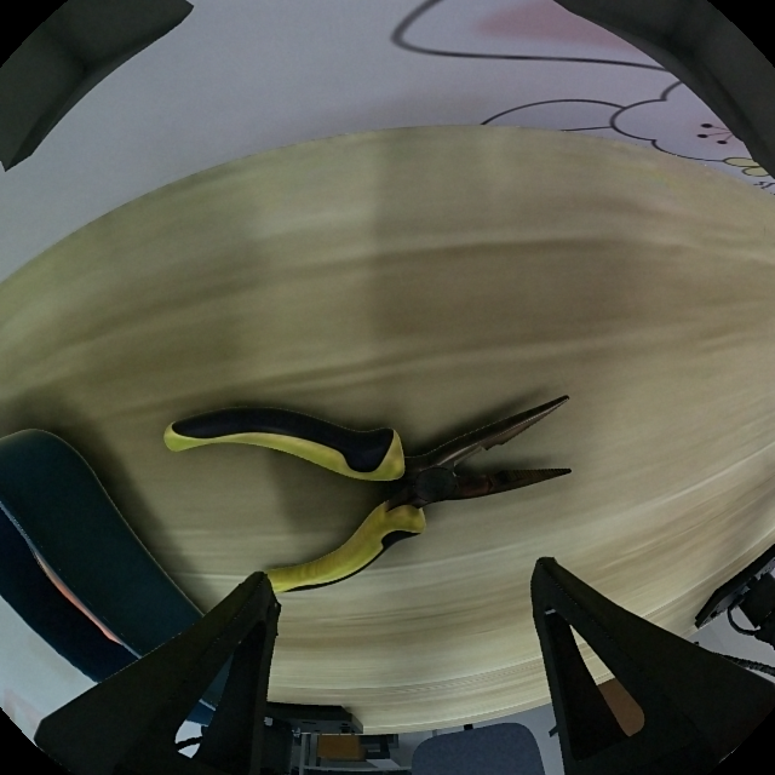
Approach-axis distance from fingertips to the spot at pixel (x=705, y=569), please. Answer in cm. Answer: About 6.1 cm.
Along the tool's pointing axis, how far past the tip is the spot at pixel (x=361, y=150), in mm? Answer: 49 mm forward.
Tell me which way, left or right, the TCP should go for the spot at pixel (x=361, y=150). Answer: My answer: left.
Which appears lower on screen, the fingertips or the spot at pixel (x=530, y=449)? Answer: The fingertips are lower in the image.
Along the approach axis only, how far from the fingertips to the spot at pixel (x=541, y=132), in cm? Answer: 5.1 cm in the pointing direction.
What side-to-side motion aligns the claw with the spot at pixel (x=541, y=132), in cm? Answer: 4.9 cm to the right to line up with the spot at pixel (x=541, y=132).
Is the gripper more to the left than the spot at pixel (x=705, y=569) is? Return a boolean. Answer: True
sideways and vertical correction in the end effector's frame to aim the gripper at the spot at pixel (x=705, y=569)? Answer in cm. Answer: The alignment correction needed for the spot at pixel (x=705, y=569) in the gripper frame is 30.1 cm to the right and 14.9 cm down.
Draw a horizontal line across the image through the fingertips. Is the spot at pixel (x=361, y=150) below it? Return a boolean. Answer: False.
